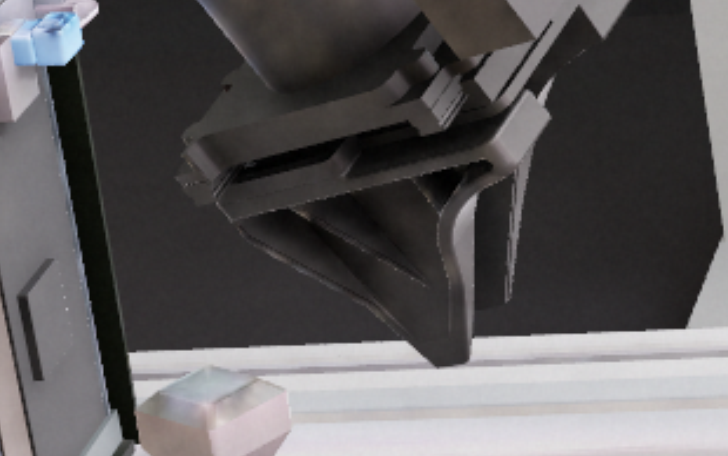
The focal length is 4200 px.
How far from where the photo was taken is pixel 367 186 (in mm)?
1012

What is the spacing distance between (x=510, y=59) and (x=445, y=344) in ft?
0.38

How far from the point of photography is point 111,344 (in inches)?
54.66

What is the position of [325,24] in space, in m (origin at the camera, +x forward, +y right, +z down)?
(0.996, -0.009, -0.048)

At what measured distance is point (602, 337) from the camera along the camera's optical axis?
1443 mm

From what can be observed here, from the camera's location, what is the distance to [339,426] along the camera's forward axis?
140.7cm

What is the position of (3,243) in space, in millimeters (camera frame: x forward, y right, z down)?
(1312, -112, 5)

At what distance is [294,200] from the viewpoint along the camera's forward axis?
1.03 metres

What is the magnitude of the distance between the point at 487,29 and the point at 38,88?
43.4 centimetres

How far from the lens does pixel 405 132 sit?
1.01m

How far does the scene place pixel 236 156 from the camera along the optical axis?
1.03 metres

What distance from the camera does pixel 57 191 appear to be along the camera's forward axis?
135.8 centimetres

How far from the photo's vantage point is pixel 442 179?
1017 millimetres

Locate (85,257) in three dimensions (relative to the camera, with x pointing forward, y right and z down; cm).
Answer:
(137.8, -9.1, 1.0)
